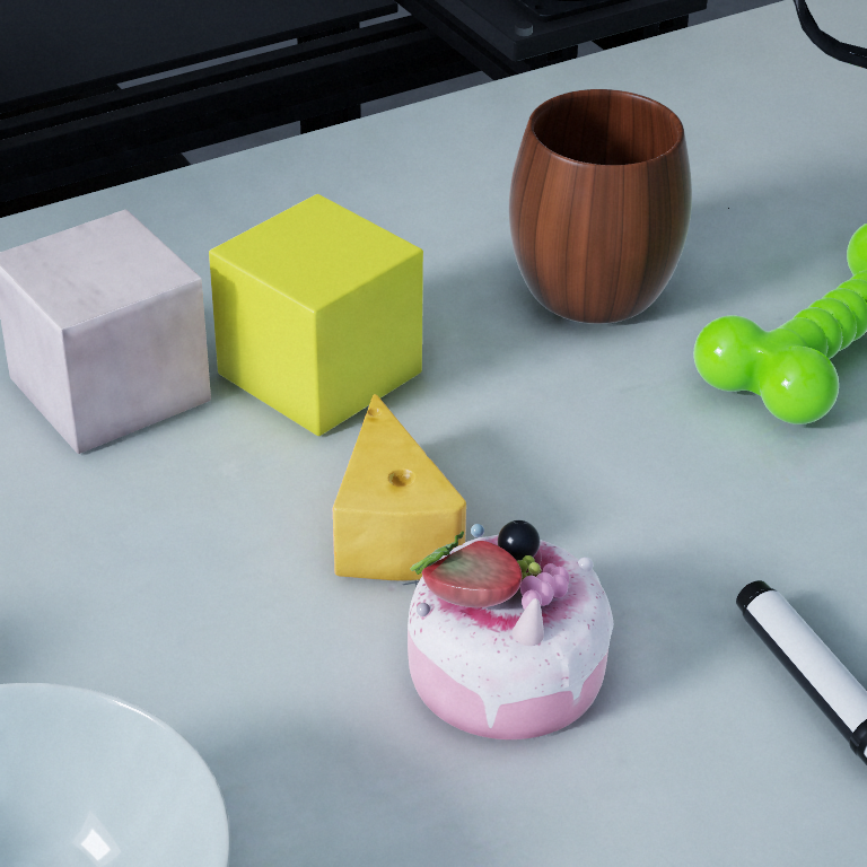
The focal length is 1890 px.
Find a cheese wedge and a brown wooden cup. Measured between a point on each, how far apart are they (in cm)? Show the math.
Cheese wedge: pixel (387, 498), depth: about 66.2 cm
Brown wooden cup: pixel (629, 172), depth: about 74.5 cm
Offset across the image: about 15.6 cm
Depth offset = 74.5 - 66.2 = 8.3 cm
Distance = sqrt(offset across the image^2 + depth offset^2) = sqrt(15.6^2 + 8.3^2) = 17.7 cm
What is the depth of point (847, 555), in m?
0.69
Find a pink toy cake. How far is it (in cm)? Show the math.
Position in the image: (531, 662)
Edge pixels: (510, 521), (510, 739)
Size in pixels = 739 - 521 = 218 px
Actual size: about 7.1 cm
Distance = focal length * actual size / size in pixels = 1890 * 7.1 / 218 = 61.6 cm
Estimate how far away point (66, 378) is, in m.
0.71
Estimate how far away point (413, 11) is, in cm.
107.9
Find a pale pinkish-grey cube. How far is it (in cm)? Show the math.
Position in the image: (93, 349)
Edge pixels: (71, 228), (140, 428)
Size in pixels = sqrt((140 - 71)^2 + (428 - 228)^2) = 212 px
Actual size: about 8.3 cm
Distance = focal length * actual size / size in pixels = 1890 * 8.3 / 212 = 74.0 cm
